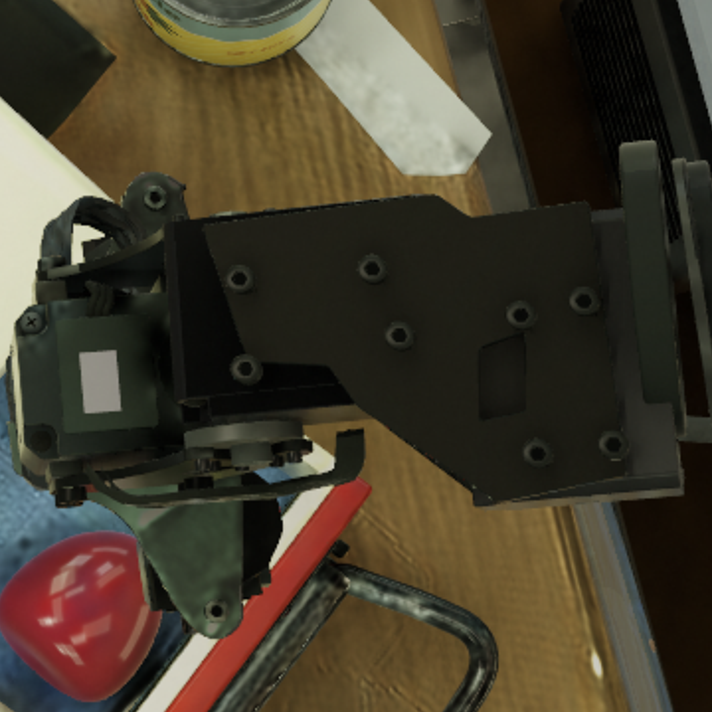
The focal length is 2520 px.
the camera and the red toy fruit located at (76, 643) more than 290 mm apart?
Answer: yes
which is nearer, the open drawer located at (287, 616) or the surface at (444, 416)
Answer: Pretty sure it's the surface at (444, 416).
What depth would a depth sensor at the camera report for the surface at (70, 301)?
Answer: Roughly 460 mm from the viewpoint.
